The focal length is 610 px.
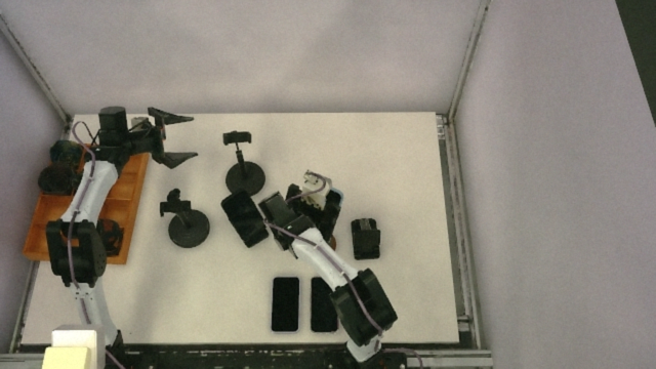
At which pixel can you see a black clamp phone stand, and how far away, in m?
(193,234), 1.664 m

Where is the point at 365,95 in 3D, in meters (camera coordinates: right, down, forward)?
(0.113, -0.269, 1.855)

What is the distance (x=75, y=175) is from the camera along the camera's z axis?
5.665 ft

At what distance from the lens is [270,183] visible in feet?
5.772

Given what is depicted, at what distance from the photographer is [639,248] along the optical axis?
778 mm

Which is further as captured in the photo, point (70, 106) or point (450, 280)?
point (70, 106)

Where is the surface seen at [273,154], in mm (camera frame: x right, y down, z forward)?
(-162, -89, 1807)

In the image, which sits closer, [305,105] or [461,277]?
[461,277]

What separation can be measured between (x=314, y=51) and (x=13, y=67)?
79.2cm

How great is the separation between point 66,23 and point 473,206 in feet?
3.887

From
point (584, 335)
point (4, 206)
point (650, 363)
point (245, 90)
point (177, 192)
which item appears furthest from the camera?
point (245, 90)

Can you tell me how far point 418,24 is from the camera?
62.44 inches

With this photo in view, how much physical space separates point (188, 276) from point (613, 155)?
1.133 m

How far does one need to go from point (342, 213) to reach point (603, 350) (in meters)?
0.911

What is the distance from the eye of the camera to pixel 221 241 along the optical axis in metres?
1.676

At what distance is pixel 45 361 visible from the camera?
53.7cm

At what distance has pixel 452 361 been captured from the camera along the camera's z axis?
4.974 feet

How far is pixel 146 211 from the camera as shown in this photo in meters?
1.722
